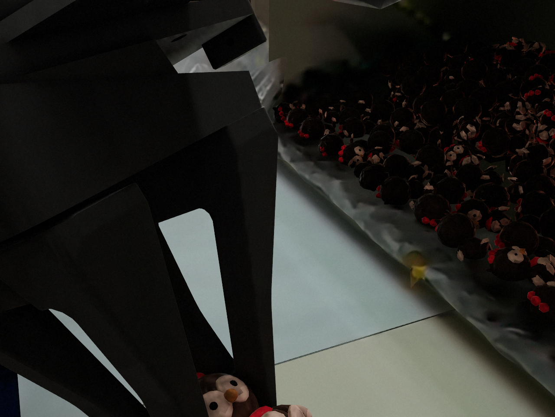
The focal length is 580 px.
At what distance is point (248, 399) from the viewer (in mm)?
144

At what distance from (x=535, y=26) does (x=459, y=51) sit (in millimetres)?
133

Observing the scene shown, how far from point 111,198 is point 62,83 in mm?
21

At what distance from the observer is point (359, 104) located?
57.6 centimetres

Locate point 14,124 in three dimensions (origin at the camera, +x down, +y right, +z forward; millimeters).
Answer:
(-13, -40, 88)

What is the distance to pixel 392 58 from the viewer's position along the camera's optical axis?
59.3 cm

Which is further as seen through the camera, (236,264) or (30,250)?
(236,264)

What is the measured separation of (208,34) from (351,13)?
18.02 inches

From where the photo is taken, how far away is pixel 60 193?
91 millimetres

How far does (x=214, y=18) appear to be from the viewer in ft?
0.438

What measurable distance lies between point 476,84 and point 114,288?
0.494 metres

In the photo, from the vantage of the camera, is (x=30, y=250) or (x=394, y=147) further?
(x=394, y=147)

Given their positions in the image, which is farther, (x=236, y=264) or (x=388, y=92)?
(x=388, y=92)

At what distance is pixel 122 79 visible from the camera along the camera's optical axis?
0.361 feet

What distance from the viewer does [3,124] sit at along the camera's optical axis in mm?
86

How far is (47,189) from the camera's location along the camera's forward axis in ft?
0.292

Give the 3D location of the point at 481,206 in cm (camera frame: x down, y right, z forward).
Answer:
(-0.1, 13.3, 37.7)
